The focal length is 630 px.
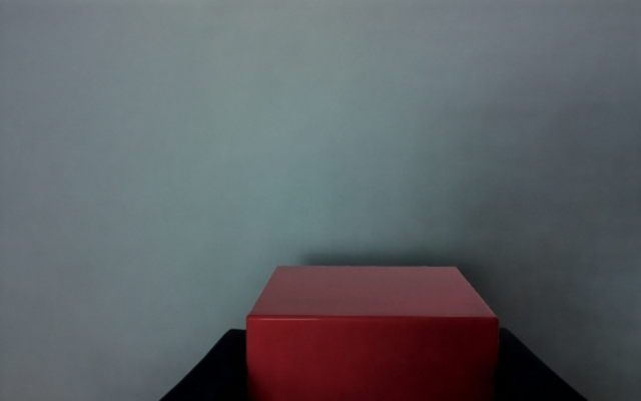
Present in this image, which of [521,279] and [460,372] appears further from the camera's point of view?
[521,279]

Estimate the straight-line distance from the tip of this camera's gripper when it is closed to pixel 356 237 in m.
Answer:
0.043

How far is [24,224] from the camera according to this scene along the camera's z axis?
0.165 metres

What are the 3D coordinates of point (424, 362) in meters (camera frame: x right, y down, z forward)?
(0.016, 0.025, 0.098)

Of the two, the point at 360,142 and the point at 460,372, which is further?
the point at 360,142

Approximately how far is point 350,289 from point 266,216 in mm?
50

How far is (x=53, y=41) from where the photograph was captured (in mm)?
159

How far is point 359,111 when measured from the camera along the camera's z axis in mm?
156

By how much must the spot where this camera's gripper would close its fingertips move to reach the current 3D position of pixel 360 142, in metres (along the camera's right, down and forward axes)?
(0.001, -0.046, 0.035)

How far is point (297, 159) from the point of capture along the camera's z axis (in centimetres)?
15.8

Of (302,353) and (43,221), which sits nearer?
(302,353)

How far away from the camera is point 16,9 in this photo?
0.158 metres

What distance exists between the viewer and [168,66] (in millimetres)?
157

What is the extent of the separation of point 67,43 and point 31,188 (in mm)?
39

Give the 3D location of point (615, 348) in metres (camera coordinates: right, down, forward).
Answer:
(0.074, 0.037, 0.158)

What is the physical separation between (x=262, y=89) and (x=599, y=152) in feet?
0.276

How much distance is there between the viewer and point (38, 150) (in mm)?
162

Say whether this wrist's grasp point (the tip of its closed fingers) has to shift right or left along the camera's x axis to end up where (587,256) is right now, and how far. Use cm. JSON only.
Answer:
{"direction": "right", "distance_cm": 5.7}

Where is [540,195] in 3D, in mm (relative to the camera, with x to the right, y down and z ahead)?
(54, -1, 155)

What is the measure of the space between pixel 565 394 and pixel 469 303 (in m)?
0.022

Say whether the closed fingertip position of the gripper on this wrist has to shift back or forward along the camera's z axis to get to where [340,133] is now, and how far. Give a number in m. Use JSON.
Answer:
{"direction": "forward", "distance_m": 0.035}

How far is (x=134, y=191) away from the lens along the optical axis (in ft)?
0.530

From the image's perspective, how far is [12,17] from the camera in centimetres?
15.9

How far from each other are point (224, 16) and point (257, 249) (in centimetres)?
5.9
